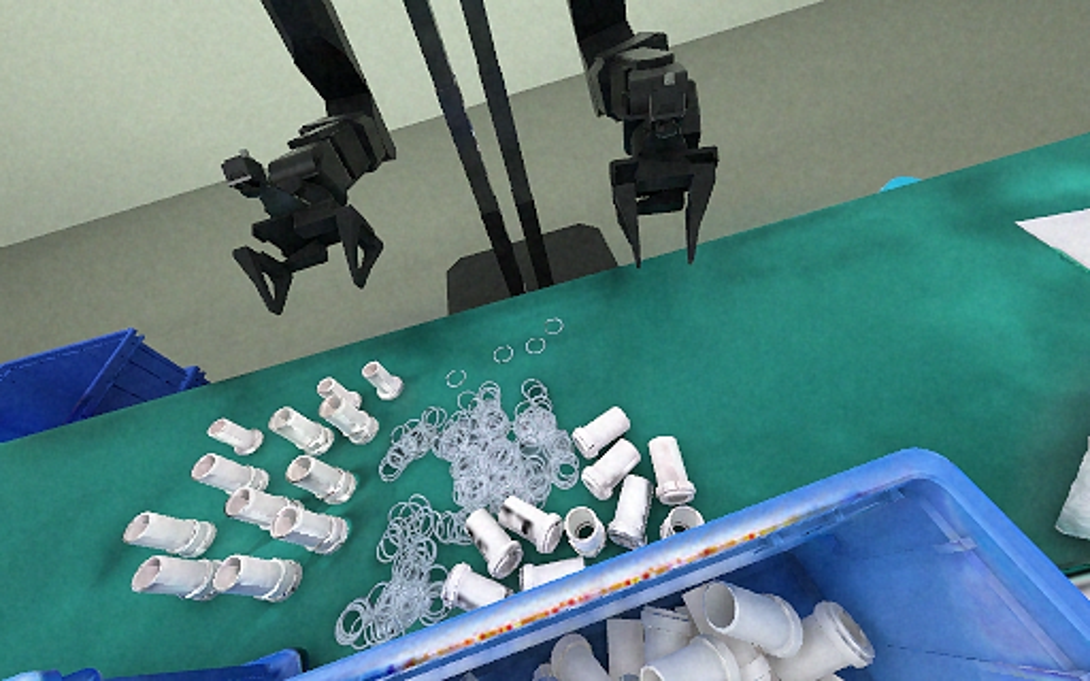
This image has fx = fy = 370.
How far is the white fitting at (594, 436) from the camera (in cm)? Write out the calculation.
Actual size ≈ 5.6 cm
Edge pixels: (577, 447), (627, 418)
Size in pixels = √((627 - 577)² + (447 - 418)²) = 58 px
Distance = focal length · actual size / size in pixels = 370 · 5.6 / 58 = 35.7 cm
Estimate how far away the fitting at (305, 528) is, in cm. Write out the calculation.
Actual size ≈ 6.3 cm
Edge pixels: (272, 520), (344, 539)
Size in pixels = √((344 - 272)² + (539 - 520)²) = 74 px
Distance = focal length · actual size / size in pixels = 370 · 6.3 / 74 = 31.5 cm
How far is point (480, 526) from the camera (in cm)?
31.0
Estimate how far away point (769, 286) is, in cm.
43.5
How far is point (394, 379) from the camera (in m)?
0.440
